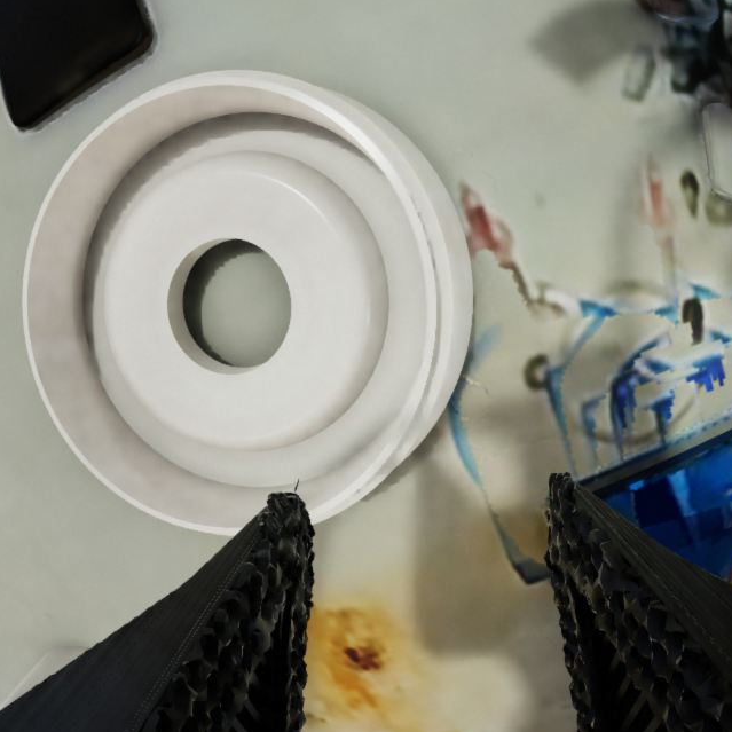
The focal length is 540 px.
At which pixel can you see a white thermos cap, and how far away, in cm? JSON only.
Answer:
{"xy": [120, 317], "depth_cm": 18.2}

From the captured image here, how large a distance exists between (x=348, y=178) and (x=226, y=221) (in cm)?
4.3

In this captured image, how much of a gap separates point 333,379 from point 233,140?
9.1 cm

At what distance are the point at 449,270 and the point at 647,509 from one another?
4.84 inches

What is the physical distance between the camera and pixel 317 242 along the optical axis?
167 millimetres

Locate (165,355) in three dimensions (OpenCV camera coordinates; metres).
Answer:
(-0.072, -0.004, 0.185)

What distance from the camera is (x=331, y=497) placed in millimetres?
161

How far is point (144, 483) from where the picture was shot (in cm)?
18.1

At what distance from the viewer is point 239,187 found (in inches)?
6.58

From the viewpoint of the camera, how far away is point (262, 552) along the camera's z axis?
75 mm

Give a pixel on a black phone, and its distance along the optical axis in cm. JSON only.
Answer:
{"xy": [92, 20], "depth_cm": 17.6}

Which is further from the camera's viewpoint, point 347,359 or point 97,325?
point 97,325

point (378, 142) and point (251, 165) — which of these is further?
point (251, 165)

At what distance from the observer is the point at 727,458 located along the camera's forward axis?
0.17 meters

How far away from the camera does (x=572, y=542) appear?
80mm

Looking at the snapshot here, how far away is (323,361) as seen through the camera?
0.574ft

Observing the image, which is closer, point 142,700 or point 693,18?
point 142,700

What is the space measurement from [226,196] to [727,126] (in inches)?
7.01

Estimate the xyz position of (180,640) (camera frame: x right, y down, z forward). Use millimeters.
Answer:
(-21, 30, 52)
